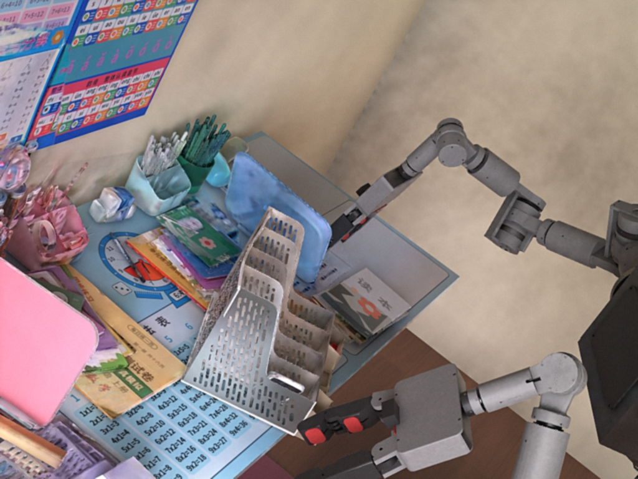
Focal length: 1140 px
Straight-line distance, the yellow test booklet at (158, 361) to the point at (266, 343)? [centimetres] A rough figure will do. Write numbers in words. Answer: Twenty-four centimetres
The green notebook at (185, 230) or the yellow test booklet at (158, 361), farther from camera? Answer: The green notebook
Let me know whether the perforated panel at (306, 404) is farther from the camera than 400 centimetres. (yes/no) Answer: No
Please tell me the depth of the point at (360, 168) as seen from the camera. [centimetres] A rough figure will do. Write numbers in words. Answer: Four hundred nineteen centimetres
is the point at (574, 418) more distant from the lens than the point at (622, 394)
(yes/no) Answer: Yes
